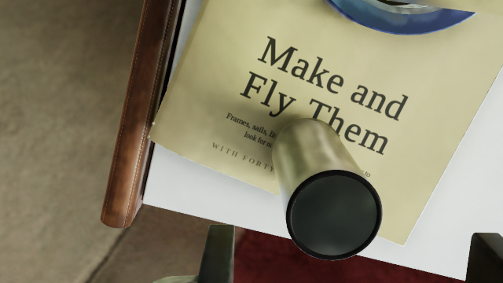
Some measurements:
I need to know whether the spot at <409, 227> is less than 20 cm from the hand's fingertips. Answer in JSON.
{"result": true}
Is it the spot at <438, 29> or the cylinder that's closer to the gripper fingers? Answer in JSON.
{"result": "cylinder"}
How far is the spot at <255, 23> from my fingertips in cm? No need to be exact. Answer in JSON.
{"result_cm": 12}
